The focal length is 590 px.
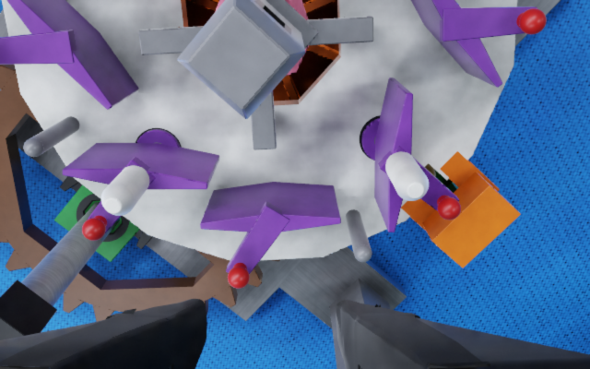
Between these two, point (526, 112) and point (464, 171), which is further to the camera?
point (526, 112)

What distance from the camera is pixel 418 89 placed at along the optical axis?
180mm

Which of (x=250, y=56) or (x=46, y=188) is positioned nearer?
(x=250, y=56)

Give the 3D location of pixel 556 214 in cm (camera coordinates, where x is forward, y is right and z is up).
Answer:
(27.3, 12.1, -1.4)

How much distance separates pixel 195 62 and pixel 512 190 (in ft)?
0.682

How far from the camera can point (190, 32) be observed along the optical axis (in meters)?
0.146

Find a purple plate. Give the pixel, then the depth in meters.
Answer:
[401, 168], 0.143 meters

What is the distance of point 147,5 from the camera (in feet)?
0.565

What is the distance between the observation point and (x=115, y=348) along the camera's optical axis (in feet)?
0.305

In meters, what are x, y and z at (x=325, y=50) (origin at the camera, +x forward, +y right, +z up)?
(0.191, 0.010, 0.043)

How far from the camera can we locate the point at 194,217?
0.193 meters

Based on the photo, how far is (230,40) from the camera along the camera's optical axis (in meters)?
0.097

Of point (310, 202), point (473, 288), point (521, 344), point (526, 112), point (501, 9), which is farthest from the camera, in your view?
point (473, 288)

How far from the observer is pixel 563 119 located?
0.259 metres

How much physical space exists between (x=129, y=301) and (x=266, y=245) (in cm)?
11.8

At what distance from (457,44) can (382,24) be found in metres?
0.031

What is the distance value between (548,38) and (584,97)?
3.2 cm

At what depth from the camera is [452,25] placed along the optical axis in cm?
14.5
